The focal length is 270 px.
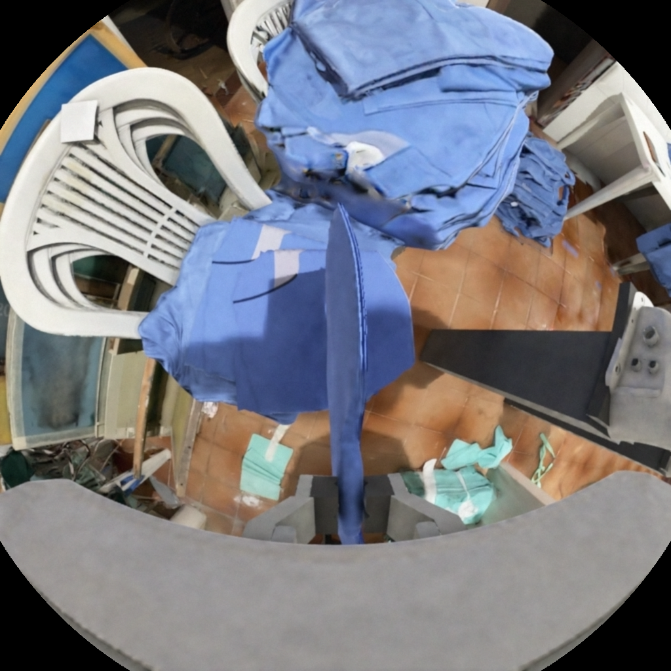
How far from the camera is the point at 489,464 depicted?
1042 mm

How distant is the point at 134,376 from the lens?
2.530 ft

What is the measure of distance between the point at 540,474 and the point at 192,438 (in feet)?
5.649

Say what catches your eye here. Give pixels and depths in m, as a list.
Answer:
- folded blue shirts (342,257): 0.154 m

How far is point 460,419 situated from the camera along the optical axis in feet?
3.591

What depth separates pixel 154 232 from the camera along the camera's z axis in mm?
427

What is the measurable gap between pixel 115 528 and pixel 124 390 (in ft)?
3.311

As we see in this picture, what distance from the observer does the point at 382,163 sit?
341 millimetres

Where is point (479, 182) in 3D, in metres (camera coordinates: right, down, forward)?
(0.253, -0.269, 0.378)

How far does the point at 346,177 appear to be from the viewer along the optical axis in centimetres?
40.1

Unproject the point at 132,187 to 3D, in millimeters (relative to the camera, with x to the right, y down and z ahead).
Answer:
(-345, -251, 321)

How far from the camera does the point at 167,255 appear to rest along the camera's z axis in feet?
1.584

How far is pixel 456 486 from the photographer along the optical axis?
3.200ft

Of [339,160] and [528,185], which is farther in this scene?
[528,185]

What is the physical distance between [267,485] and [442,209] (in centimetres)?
123.6

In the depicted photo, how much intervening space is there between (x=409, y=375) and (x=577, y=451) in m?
1.333

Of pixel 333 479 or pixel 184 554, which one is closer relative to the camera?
pixel 184 554

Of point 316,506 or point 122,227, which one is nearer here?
point 316,506
